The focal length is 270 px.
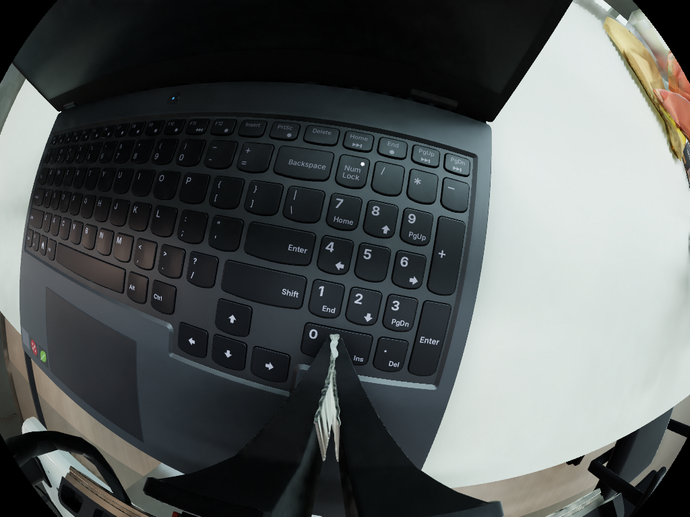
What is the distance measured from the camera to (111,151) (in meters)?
0.113

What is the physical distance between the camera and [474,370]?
0.127 m

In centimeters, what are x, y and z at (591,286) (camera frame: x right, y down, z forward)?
(17.2, 1.9, 12.9)

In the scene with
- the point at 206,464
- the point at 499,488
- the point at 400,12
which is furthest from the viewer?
the point at 499,488

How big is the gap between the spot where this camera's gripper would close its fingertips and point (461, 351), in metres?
0.056

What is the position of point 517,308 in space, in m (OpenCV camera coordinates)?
(0.098, 0.029, 0.129)

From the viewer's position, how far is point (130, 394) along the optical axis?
0.106 meters

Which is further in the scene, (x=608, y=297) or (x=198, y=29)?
(x=608, y=297)

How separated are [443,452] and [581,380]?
11.5 centimetres

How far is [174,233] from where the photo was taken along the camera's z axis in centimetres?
11.1

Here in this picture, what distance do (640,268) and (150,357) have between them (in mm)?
365

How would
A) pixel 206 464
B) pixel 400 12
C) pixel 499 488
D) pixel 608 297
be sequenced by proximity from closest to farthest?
pixel 400 12 < pixel 206 464 < pixel 608 297 < pixel 499 488

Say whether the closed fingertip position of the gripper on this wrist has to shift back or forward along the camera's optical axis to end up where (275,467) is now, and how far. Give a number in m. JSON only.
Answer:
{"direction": "back", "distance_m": 0.060}

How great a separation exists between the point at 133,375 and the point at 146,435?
43 millimetres

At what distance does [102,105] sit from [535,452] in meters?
0.409

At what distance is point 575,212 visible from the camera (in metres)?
0.132

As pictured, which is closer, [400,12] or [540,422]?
[400,12]

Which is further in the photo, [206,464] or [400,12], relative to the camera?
[206,464]

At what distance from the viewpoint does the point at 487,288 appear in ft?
0.425

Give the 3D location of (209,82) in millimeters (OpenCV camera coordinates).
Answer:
(-78, -101, 115)

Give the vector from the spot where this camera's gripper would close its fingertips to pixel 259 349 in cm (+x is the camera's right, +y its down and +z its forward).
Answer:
(-3.4, 0.3, 0.3)

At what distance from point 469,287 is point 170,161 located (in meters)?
0.159

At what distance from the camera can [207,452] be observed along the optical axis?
4.13 inches

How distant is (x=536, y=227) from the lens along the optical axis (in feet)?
0.431

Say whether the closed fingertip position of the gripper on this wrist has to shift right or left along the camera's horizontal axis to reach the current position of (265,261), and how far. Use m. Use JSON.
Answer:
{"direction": "left", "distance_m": 0.030}

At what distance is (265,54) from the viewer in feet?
0.316

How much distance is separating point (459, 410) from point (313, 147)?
0.159 meters
